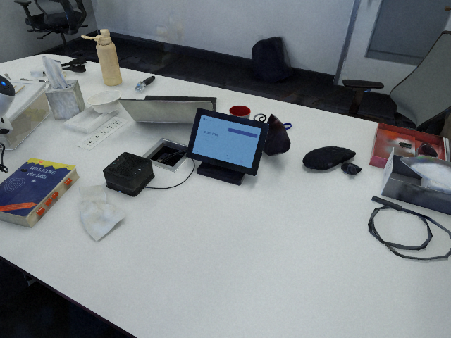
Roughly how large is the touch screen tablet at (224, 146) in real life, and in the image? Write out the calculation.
Physical size ≈ 26.1 cm
Edge pixels: (189, 138), (261, 156)
Apparent size = √((261 − 189)² + (156 − 138)²) = 74 px
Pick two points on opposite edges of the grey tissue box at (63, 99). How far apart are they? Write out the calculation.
Physical size ≈ 14.4 cm
Edge pixels: (49, 104), (81, 95)
Apparent size = √((81 − 49)² + (104 − 95)²) = 33 px
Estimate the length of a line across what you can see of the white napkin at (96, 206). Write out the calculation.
Physical size ≈ 9.9 cm
Edge pixels: (81, 219), (106, 198)
Apparent size = √((106 − 81)² + (219 − 198)²) = 33 px
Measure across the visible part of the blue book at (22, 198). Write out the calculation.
Physical size ≈ 24.6 cm
Edge pixels: (1, 221), (57, 162)
Apparent size = √((57 − 1)² + (221 − 162)²) = 81 px
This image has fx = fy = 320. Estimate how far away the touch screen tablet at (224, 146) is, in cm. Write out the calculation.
Depth = focal length × physical size ÷ apparent size = 320 × 26.1 ÷ 74 = 112.9 cm
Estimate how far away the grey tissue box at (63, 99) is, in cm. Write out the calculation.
Depth = focal length × physical size ÷ apparent size = 320 × 14.4 ÷ 33 = 139.6 cm
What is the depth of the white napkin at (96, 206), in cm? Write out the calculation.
Depth = focal length × physical size ÷ apparent size = 320 × 9.9 ÷ 33 = 96.0 cm
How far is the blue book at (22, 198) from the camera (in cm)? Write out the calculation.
Depth = focal length × physical size ÷ apparent size = 320 × 24.6 ÷ 81 = 97.2 cm
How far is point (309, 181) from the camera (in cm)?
112.4
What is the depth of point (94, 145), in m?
1.258
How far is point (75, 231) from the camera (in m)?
0.939
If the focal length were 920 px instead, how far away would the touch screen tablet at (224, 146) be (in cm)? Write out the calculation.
Depth = focal length × physical size ÷ apparent size = 920 × 26.1 ÷ 74 = 324.5 cm
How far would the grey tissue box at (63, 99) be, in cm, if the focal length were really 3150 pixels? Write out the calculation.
Depth = focal length × physical size ÷ apparent size = 3150 × 14.4 ÷ 33 = 1374.5 cm
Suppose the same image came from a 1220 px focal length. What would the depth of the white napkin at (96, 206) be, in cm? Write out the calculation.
Depth = focal length × physical size ÷ apparent size = 1220 × 9.9 ÷ 33 = 366.0 cm
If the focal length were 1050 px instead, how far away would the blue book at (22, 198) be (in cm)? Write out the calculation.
Depth = focal length × physical size ÷ apparent size = 1050 × 24.6 ÷ 81 = 318.9 cm
